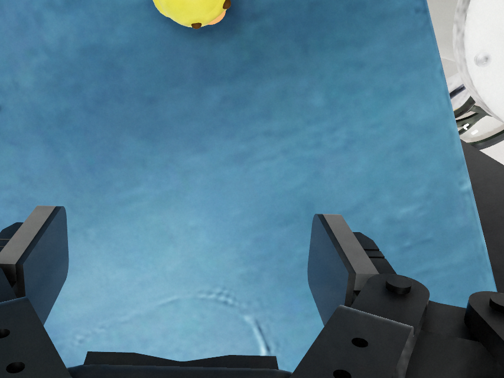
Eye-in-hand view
In which lateral direction, left or right, does the point at 501,289 sit relative to the gripper?
[A] left
[B] right

B

If the hand keeps moving straight where it points, how far until the fingertips are level with the point at 501,289?
[A] 6 cm
[B] 13 cm
[C] 26 cm

C

How far in front of the tool tip does the point at 196,22 sit along the gripper's axis, ignoring sideways offset?
[A] 10 cm
[B] 5 cm

A

If I want the fingers aimed exactly at the point at 196,22, how do I shift them without going forward?
[A] right: 0 cm / up: 5 cm
[B] right: 0 cm / down: 5 cm

A

Check the wrist cam and decide if the hand goes up or down to aim at the point at 501,289.
[A] down
[B] up

A

